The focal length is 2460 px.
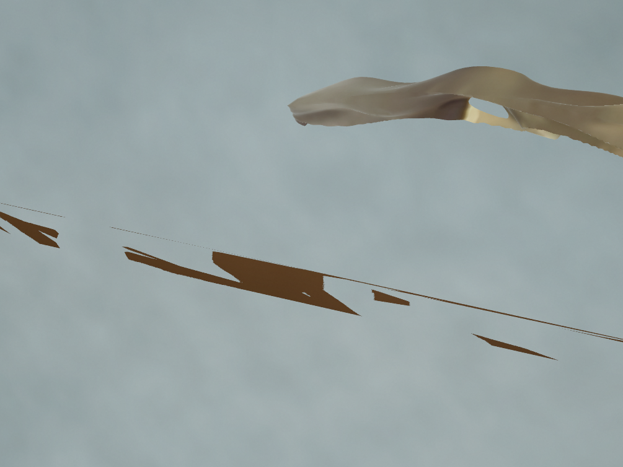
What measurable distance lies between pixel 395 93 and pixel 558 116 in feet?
0.28

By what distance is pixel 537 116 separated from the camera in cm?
114.5

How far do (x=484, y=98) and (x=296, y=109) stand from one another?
9.9 centimetres

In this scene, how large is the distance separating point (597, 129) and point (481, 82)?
0.07 m

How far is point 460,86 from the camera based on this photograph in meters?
1.16

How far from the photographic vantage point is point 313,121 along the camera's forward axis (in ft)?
3.97

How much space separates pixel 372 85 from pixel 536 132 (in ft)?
0.28

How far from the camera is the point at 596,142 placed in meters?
1.14

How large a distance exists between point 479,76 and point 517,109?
33 mm

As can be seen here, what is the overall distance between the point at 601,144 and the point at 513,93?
47 millimetres

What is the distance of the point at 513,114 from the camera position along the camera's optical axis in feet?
3.81

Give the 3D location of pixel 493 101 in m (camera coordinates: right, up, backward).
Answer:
(0.085, 0.061, -1.143)

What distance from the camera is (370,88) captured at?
118.4 centimetres

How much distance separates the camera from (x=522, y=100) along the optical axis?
3.722 feet

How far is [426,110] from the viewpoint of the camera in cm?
118.3

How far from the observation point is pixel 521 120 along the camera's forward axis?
3.786 ft

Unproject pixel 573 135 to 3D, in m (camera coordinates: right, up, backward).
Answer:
(0.121, 0.045, -1.138)

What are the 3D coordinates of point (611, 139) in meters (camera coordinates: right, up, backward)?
(0.136, 0.043, -1.118)
